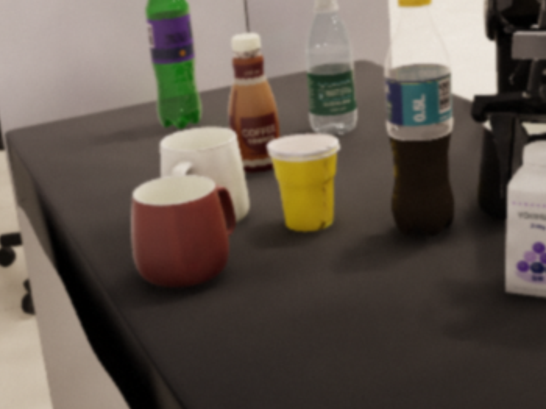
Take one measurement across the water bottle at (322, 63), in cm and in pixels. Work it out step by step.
Actual size ~ 6.1 cm
Edges: (306, 65), (353, 62)
Size in pixels = sqrt((353 - 306)**2 + (65 - 62)**2) = 47 px
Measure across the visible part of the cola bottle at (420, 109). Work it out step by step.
Actual size ~ 6.1 cm
Edges: (387, 111), (452, 108)
Size in pixels = sqrt((452 - 387)**2 + (111 - 108)**2) = 65 px
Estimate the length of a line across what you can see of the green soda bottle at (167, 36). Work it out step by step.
Actual size ~ 6.1 cm
Edges: (148, 39), (193, 34)
Size in pixels = sqrt((193 - 148)**2 + (39 - 34)**2) = 45 px
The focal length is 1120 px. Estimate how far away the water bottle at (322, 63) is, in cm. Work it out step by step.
Distance = focal length * actual size / size in pixels = 1120 * 6.1 / 47 = 145.4 cm
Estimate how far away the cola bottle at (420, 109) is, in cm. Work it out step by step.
Distance = focal length * actual size / size in pixels = 1120 * 6.1 / 65 = 105.1 cm
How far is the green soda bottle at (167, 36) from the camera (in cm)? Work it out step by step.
Distance = focal length * actual size / size in pixels = 1120 * 6.1 / 45 = 151.8 cm
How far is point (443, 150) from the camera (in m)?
1.072
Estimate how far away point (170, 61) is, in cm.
151.6
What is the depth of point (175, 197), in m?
1.105
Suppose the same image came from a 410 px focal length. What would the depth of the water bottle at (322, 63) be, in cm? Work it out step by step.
Distance = focal length * actual size / size in pixels = 410 * 6.1 / 47 = 53.2 cm
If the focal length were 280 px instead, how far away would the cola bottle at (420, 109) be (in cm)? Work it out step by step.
Distance = focal length * actual size / size in pixels = 280 * 6.1 / 65 = 26.3 cm
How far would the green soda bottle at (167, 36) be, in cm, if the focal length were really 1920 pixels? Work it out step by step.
Distance = focal length * actual size / size in pixels = 1920 * 6.1 / 45 = 260.3 cm
